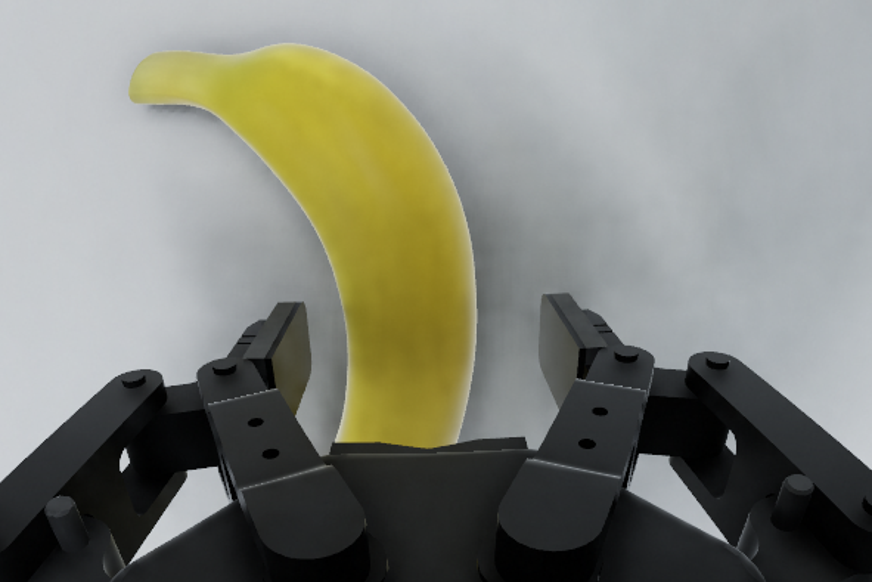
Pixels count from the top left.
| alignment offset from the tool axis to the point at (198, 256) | left: 72 mm and up: 13 mm |
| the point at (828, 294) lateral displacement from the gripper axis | right: 160 mm |
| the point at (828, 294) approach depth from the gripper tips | 31 mm |
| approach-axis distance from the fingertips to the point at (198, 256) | 27 mm |
